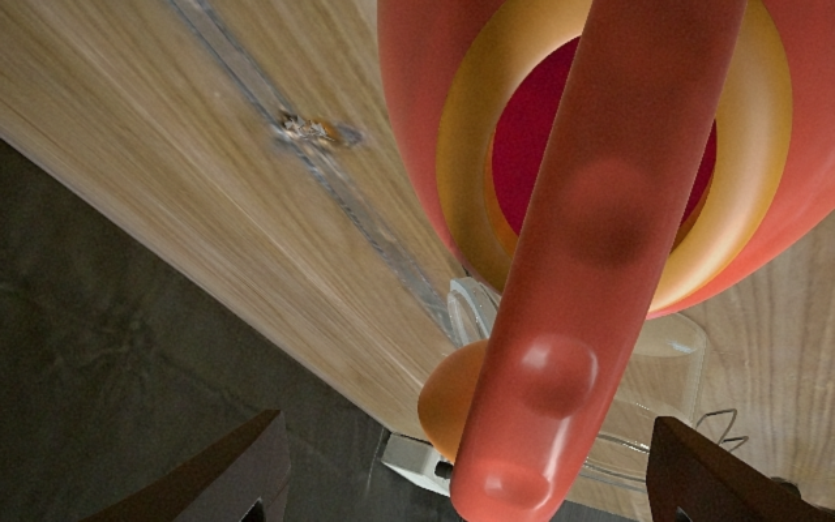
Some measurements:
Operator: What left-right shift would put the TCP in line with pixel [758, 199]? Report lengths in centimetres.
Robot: right: 5 cm
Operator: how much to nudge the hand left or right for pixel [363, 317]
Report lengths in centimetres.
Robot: left: 7 cm
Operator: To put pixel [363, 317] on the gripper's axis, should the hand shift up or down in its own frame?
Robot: down
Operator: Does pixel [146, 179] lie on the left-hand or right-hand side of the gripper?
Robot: left
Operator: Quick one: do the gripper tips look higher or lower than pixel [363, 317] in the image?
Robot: lower
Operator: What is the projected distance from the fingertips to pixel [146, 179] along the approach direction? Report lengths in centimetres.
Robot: 31 cm
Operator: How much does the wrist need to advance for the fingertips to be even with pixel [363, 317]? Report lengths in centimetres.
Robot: 37 cm
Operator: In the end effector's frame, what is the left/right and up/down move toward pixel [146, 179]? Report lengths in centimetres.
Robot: left: 20 cm, down: 6 cm
